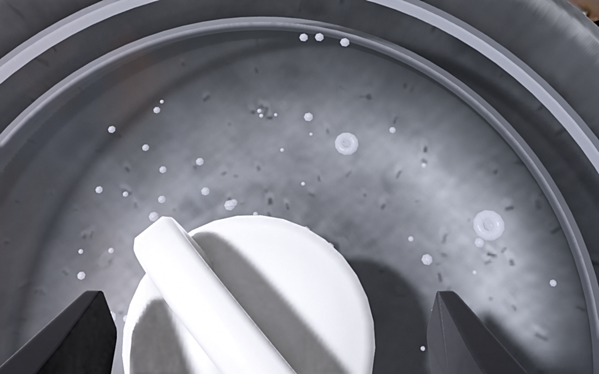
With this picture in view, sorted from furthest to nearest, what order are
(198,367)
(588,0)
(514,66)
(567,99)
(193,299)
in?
(588,0)
(567,99)
(514,66)
(198,367)
(193,299)

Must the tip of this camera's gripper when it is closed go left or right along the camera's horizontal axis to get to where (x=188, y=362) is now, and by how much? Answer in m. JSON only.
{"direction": "left", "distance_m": 0.018}

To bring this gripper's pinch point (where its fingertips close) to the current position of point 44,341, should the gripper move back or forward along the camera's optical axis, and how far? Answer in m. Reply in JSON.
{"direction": "back", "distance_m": 0.021}

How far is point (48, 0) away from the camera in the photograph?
181mm

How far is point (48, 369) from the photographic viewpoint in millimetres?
76

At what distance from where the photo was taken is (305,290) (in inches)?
4.50

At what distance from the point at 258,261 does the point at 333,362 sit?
2.7 centimetres

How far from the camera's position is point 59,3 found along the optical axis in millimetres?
183

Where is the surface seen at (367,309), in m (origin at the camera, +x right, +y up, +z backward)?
(0.015, -0.027, -0.117)

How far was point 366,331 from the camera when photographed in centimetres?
11.4

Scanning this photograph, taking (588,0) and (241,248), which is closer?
(241,248)

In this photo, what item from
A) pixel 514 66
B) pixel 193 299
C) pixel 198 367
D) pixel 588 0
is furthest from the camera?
pixel 588 0

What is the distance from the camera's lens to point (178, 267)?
9.0 centimetres

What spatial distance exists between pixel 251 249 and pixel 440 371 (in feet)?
0.154

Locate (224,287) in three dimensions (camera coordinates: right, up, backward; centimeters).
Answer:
(-1.3, -1.7, -8.8)

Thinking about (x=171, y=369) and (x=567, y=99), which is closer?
(x=171, y=369)

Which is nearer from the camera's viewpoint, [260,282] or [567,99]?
[260,282]

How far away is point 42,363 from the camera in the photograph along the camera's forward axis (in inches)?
2.96

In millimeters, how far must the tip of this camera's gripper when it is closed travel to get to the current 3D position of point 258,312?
12

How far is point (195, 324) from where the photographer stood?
85 mm

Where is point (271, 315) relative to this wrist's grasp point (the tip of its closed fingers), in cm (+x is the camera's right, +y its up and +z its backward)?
(0.0, -0.4, -1.1)

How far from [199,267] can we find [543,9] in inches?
5.61

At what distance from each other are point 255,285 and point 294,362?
0.059 feet

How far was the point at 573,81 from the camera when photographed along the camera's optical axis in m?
0.173

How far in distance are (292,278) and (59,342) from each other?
0.164 feet

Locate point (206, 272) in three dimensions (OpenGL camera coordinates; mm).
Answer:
(-16, -15, -89)
